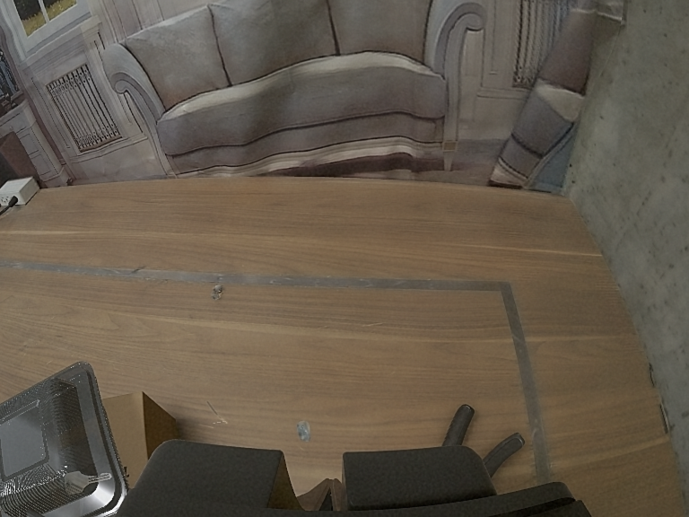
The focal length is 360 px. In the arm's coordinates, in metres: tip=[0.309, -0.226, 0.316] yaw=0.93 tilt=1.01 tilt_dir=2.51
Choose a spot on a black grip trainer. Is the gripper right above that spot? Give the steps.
Black grip trainer: pixel (497, 453)
Where the gripper would land: (340, 507)
Offset right in the image ≈ 0.163 m
Offset up in the image ≈ 0.041 m
Image right, in the arm's axes = (cos(yaw), sin(yaw)) = (cos(0.93), sin(0.93)) = (0.598, 0.802)
Image up, in the arm's axes = (-sin(yaw), cos(yaw)) = (-0.802, 0.598)
Move = offset right · image right + offset up · image up = 0.163 · (0.598, 0.802) + 0.041 · (-0.802, 0.598) = (0.065, 0.155) m
Goal = tip + move = (0.309, -0.226) + (0.065, 0.155) = (0.374, -0.071) m
Length of the move = √(0.065² + 0.155²) = 0.168 m
Lined up (within 0.02 m)? 0.168 ≥ 0.02, so no
